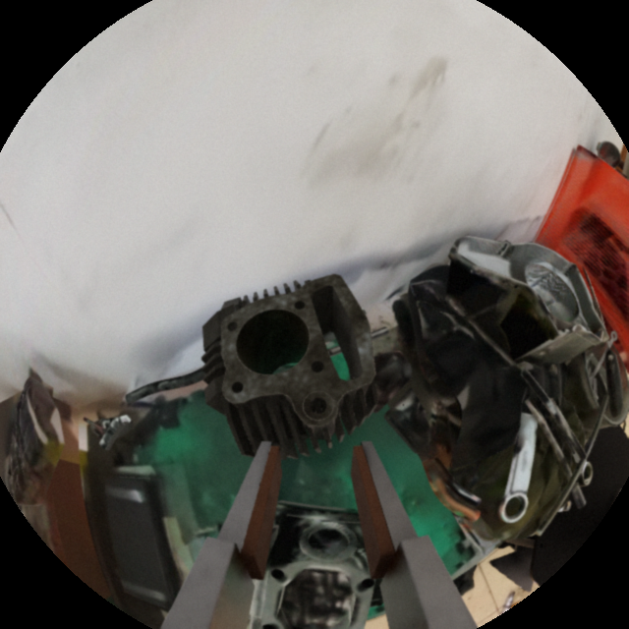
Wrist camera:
direct distance the silver engine side cover at column 540, row 279–the spot at column 506, row 434 = 19.9 cm
more distant: the silver wrench at column 527, row 420 or the silver engine side cover at column 540, row 279 = the silver engine side cover
the silver wrench at column 527, row 420 to the dark finned cylinder block at column 249, row 384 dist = 26.4 cm
the spot at column 283, row 305 minus the dark finned cylinder block at column 249, row 384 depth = 3.7 cm
the spot at column 511, row 248 z distance from camera = 20.4 cm
further back: the spot at column 512, row 333 or the spot at column 558, row 321 = the spot at column 512, row 333
